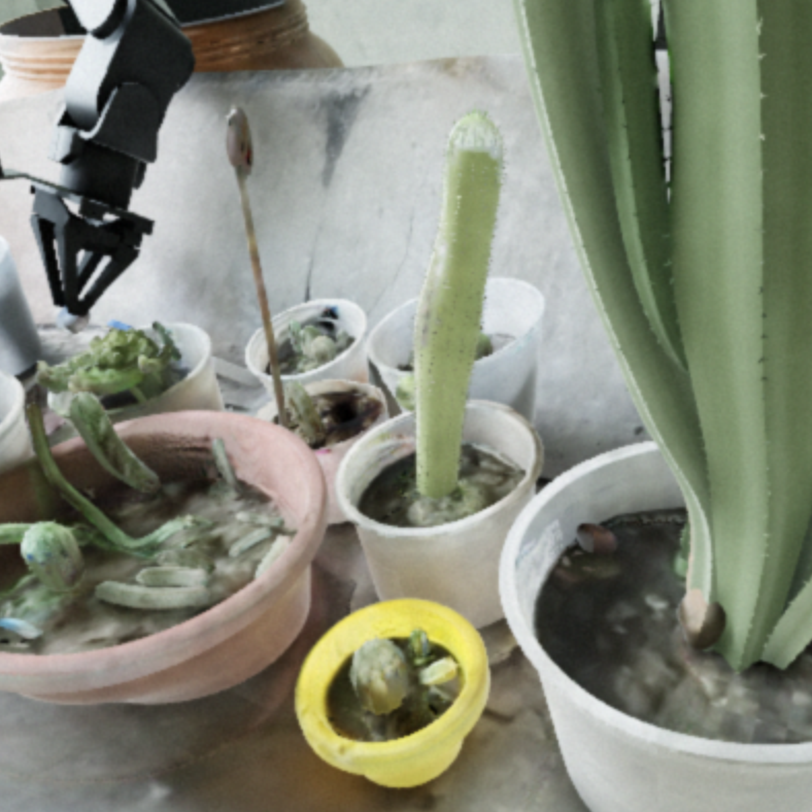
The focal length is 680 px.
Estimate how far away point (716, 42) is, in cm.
11.4
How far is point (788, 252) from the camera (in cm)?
12.5
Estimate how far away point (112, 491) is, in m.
0.404
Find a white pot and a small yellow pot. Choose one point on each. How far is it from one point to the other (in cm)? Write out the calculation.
White pot: pixel (404, 569), depth ~ 32.3 cm
Small yellow pot: pixel (398, 660), depth ~ 25.8 cm
Gap across the image ~ 2.3 cm
Depth gap = 32.3 - 25.8 = 6.5 cm
Distance = sqrt(gap across the image**2 + depth gap**2) = sqrt(2.3**2 + 6.5**2) = 6.9 cm
